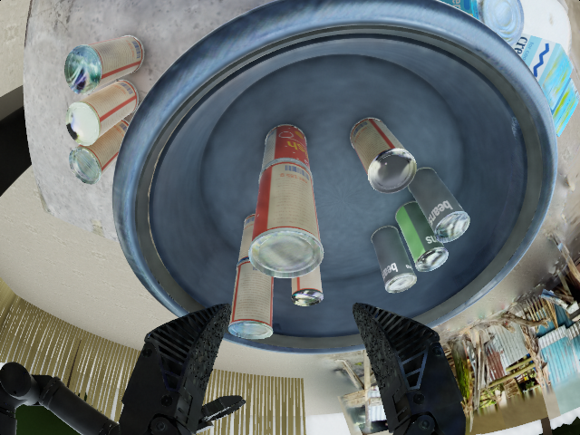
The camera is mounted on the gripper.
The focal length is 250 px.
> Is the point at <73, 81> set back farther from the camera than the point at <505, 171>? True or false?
False.
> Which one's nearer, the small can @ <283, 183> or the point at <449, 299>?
The small can @ <283, 183>.
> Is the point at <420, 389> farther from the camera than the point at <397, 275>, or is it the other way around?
The point at <397, 275>.
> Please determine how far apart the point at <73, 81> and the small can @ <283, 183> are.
236 mm.
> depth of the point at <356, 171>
326 mm.
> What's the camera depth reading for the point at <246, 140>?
294 mm.
